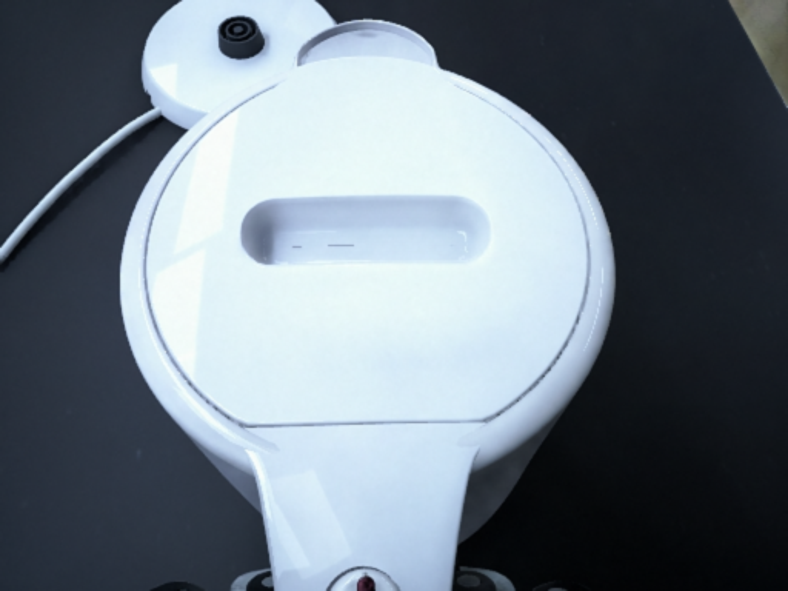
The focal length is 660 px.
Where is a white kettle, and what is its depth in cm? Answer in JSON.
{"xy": [427, 303], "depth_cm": 15.1}
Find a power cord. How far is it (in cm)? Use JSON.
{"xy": [100, 153], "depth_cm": 39.7}
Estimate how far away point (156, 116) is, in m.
0.416
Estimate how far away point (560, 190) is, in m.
0.167
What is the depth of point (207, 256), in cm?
15.8
